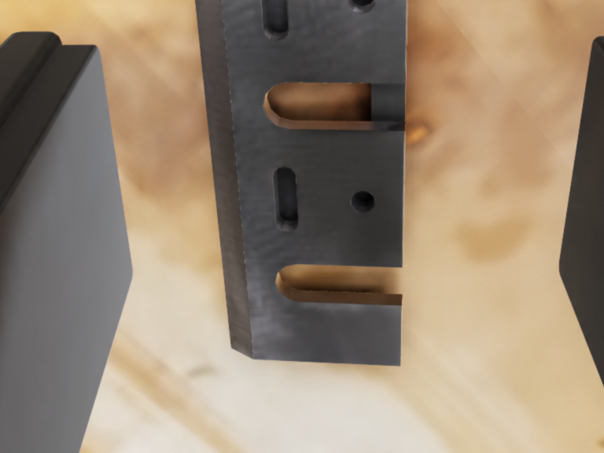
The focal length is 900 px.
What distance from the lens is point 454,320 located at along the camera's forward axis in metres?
0.140

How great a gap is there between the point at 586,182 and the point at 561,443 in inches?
3.69

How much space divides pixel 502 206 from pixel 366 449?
0.050 metres

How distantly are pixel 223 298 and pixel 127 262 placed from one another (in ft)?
0.191

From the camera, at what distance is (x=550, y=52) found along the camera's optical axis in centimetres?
11.8

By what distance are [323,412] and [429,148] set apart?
0.050m

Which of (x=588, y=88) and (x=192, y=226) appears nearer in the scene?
(x=588, y=88)

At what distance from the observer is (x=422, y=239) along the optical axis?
13.2 cm

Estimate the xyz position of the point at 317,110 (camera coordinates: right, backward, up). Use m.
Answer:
(0.002, -0.122, 0.016)

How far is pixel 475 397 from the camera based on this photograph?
148 millimetres

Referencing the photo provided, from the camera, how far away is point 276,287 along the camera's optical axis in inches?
5.16

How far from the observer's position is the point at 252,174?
122 mm

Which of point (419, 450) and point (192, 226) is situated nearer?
point (192, 226)

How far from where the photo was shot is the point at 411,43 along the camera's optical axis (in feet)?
0.385

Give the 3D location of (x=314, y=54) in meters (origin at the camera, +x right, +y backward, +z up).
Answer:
(0.002, -0.112, 0.021)

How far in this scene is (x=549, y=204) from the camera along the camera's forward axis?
0.426 ft

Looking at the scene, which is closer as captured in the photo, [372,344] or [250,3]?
[250,3]

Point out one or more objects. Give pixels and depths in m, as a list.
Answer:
- dark grey planer blade [316,218]: 0.124 m
